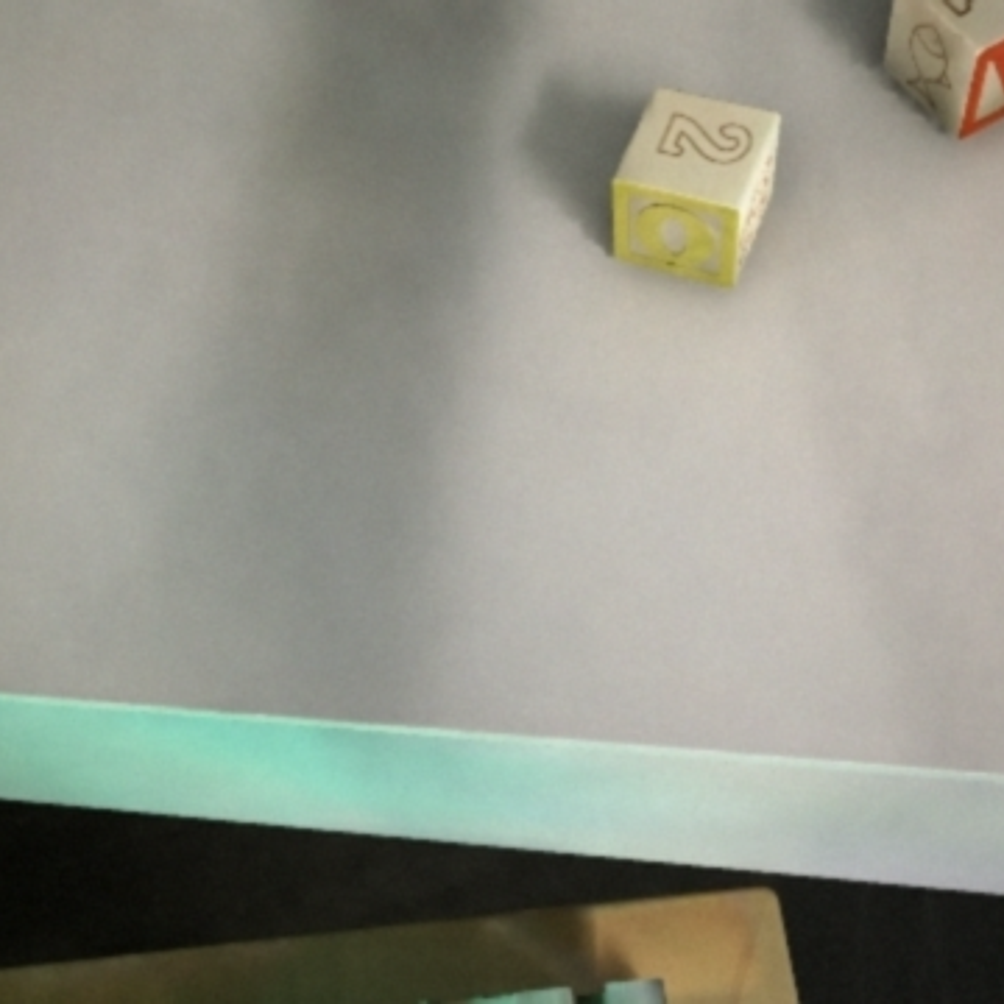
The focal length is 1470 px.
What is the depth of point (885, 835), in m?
0.331
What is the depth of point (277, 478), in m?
0.344
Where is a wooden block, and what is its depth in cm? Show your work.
Position in the image: (704, 174)
Edge pixels: (670, 272), (715, 98)
Span in pixels = sqrt((715 - 670)^2 + (272 - 98)^2) = 180 px
Physical span: about 4.1 cm
Distance from the camera = focal length * physical span / span in pixels = 1470 * 4.1 / 180 = 33.5 cm
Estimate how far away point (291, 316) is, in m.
0.367
